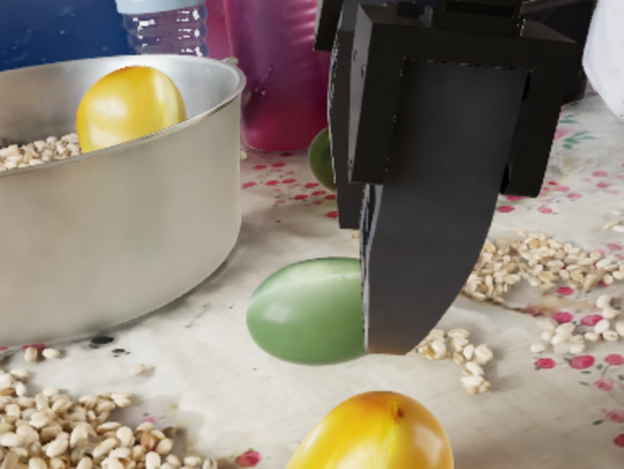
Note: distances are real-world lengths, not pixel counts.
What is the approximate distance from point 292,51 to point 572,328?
393mm

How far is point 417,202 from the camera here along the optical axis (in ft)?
0.561

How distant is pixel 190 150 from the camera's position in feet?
1.518

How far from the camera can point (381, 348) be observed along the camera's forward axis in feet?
0.690

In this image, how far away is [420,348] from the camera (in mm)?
417

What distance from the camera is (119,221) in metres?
0.442

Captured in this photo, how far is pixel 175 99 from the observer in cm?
52.2

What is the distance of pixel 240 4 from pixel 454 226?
1.903 ft

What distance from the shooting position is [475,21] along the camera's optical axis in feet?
0.504

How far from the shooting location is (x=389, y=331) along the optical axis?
201 mm

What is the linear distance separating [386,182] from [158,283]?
12.86 inches

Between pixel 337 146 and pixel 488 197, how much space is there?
122mm

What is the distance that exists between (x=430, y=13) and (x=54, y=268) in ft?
1.088

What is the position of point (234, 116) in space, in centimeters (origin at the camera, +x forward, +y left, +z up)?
(50.9, 4.8, 7.3)

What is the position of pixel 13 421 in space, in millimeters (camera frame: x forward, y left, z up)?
(367, 138, -86)

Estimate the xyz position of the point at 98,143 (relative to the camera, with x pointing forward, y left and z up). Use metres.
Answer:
(0.511, 0.134, 0.056)

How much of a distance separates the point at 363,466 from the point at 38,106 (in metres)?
0.499

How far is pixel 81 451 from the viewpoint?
0.352m
